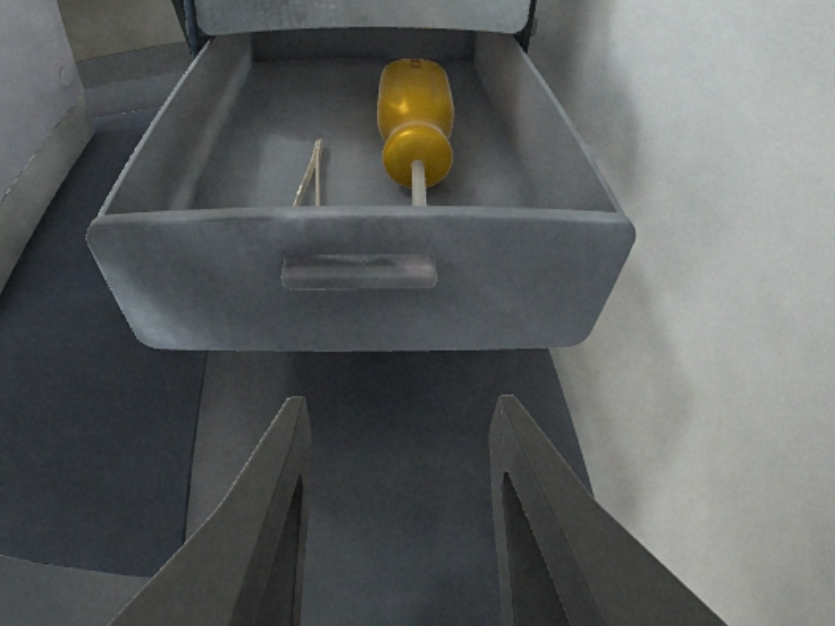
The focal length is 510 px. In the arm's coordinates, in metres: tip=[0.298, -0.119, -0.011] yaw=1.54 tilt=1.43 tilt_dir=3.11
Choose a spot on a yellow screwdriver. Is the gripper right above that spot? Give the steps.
Yellow screwdriver: pixel (417, 165)
Going straight down, the gripper lands at: (393, 507)
Gap right in the image ~ 0.007 m
Gap up in the image ~ 0.078 m
Image right, in the arm's axes = (cos(yaw), sin(yaw)) = (cos(1.54), sin(1.54)) = (0.031, 1.000)
Image up, in the arm's axes = (-sin(yaw), cos(yaw)) = (-1.000, 0.031)
Move = gap right * image right + gap up * image up = 0.007 * (0.031, 1.000) + 0.078 * (-1.000, 0.031) = (-0.078, 0.009) m
Target = tip + move = (0.298, -0.119) + (-0.078, 0.009) = (0.220, -0.110) m
Length of the move = sqrt((-0.078)**2 + 0.009**2) = 0.079 m
Lined up (within 0.02 m)? 0.079 >= 0.02, so no
